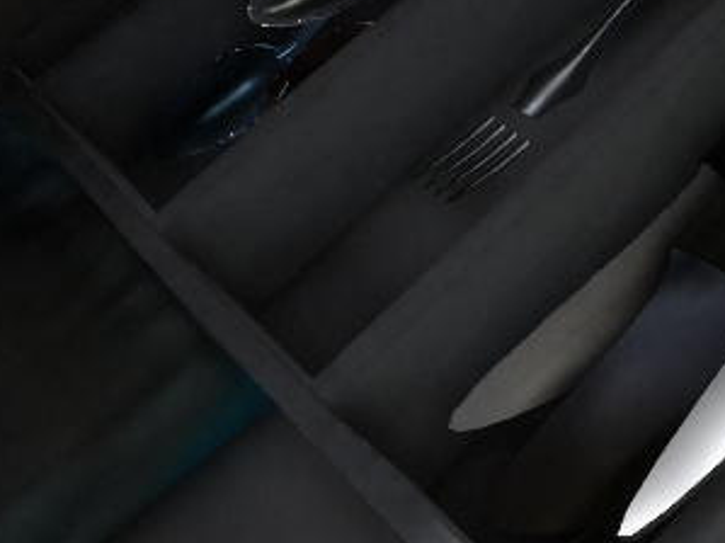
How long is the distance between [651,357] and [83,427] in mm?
134

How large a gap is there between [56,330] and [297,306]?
60 millimetres

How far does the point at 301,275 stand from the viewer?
0.995ft

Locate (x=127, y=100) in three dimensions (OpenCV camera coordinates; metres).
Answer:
(-0.074, -0.055, 0.363)

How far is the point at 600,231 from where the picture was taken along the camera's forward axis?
24.7cm

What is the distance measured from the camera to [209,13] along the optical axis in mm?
363

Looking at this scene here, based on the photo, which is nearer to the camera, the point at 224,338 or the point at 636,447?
the point at 636,447

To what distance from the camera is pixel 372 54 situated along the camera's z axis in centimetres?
29.1

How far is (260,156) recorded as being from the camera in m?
0.29

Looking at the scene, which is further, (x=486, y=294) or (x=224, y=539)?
(x=224, y=539)

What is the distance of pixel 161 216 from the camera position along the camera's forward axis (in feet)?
0.95

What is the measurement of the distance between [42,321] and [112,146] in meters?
0.09

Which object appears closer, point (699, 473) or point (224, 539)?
point (699, 473)

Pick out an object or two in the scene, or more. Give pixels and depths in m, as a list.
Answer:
- dark teal container (66,425): 0.275 m
- fork (568,73): 0.297 m

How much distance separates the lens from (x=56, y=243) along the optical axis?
31.4 cm

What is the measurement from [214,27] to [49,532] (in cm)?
16.7

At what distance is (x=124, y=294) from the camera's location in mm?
291

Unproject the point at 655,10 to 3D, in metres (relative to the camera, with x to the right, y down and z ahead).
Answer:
(0.082, -0.074, 0.297)
